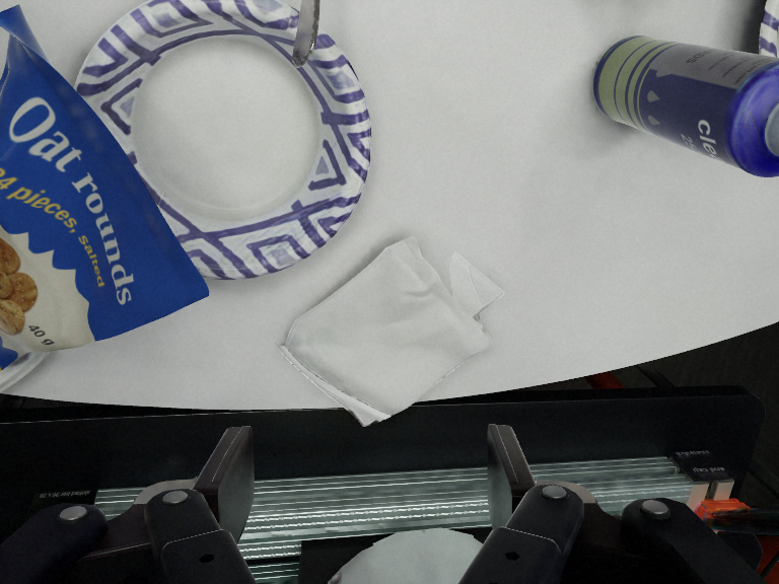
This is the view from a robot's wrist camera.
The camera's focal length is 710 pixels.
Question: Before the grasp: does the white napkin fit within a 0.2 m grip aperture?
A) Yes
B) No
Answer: A

